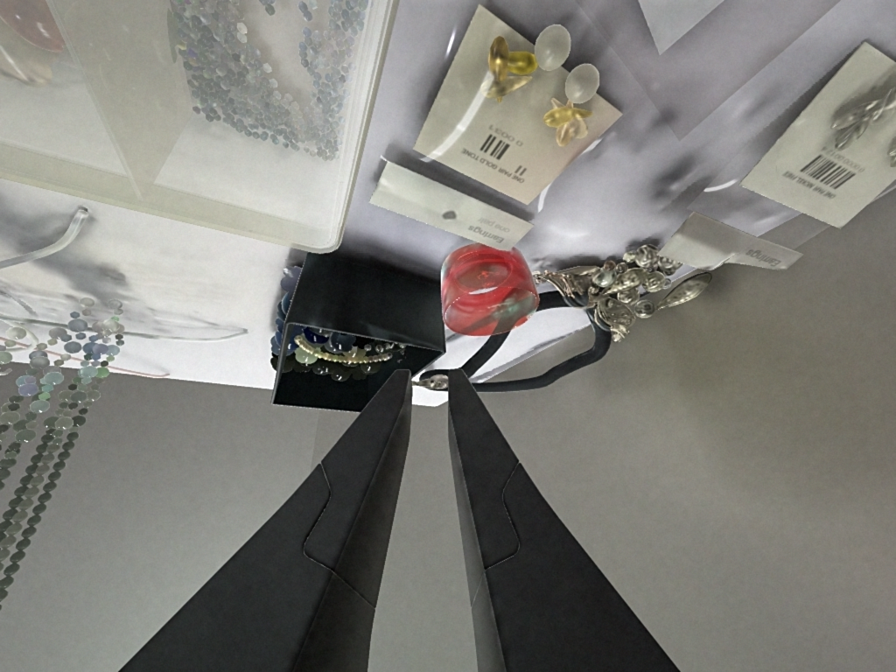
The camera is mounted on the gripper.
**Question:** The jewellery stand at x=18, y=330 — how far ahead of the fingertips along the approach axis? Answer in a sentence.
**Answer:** The jewellery stand lies ahead of the gripper tips, along the gripper axis, by 4.2 cm.

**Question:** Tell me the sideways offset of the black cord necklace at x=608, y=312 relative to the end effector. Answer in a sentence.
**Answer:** I need to move sideways to line up with the black cord necklace, and the move is 9.2 cm right.

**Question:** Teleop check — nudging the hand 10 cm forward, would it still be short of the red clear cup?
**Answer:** nope

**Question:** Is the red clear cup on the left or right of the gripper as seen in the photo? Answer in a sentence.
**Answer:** With the gripper as reference, the red clear cup sits to the right.

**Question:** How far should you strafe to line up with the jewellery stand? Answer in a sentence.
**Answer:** I need to move sideways to line up with the jewellery stand, and the move is 17.8 cm left.

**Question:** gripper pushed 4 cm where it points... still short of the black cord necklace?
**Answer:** yep

